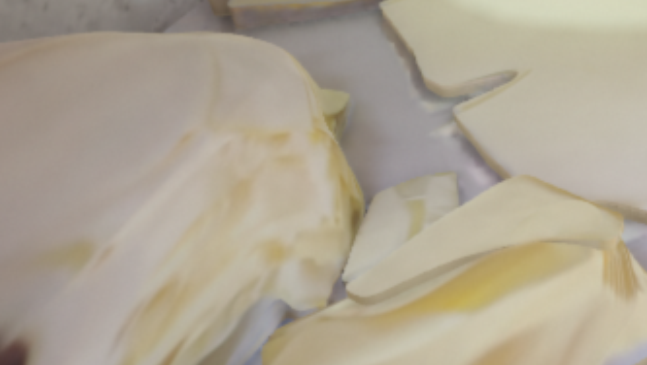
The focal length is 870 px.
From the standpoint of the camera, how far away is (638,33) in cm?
61.8

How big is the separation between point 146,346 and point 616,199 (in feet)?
0.873

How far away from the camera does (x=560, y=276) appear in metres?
0.378

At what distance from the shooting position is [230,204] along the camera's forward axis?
500 millimetres

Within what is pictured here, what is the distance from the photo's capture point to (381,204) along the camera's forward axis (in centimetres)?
52.9

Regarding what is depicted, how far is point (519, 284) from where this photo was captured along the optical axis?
1.230ft

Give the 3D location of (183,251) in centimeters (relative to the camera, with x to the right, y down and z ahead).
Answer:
(-7.3, 3.8, 48.8)

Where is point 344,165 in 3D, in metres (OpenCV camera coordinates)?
(0.014, -0.010, 0.534)

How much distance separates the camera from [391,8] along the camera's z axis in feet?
2.442

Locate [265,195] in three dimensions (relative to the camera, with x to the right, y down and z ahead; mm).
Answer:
(-31, 8, 505)

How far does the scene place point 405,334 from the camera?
377mm

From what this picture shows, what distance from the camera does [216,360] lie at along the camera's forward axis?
0.458 meters

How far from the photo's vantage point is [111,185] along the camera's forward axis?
49.3 cm

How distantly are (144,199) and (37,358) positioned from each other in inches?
3.81
